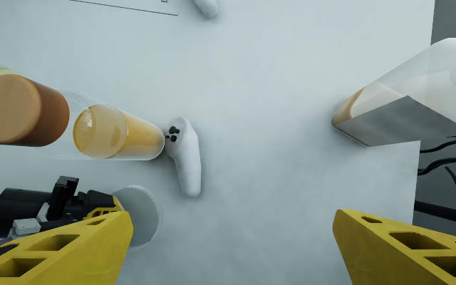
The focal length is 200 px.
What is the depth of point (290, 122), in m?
0.347
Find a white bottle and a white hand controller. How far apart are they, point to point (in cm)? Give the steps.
White bottle: pixel (383, 120), depth ~ 23.7 cm
White hand controller: pixel (184, 144), depth ~ 30.0 cm
Gap in the image plane ~ 25.1 cm
Depth gap = 30.0 - 23.7 = 6.3 cm
Straight-line distance = sqrt(gap in the image plane**2 + depth gap**2) = sqrt(25.1**2 + 6.3**2) = 25.9 cm
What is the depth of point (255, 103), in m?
0.352
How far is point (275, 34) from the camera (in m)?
0.363
